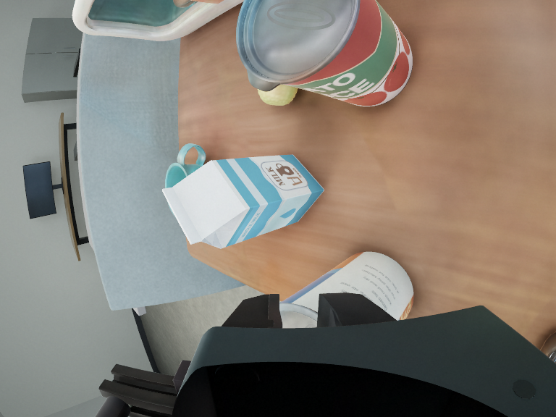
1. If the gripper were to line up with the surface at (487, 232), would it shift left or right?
right
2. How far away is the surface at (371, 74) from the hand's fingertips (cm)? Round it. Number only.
11
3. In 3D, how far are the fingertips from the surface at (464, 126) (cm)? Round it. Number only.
13
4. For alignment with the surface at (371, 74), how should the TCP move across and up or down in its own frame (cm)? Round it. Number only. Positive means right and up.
(3, 10)
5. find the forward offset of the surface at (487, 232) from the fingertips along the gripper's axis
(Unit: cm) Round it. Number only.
4
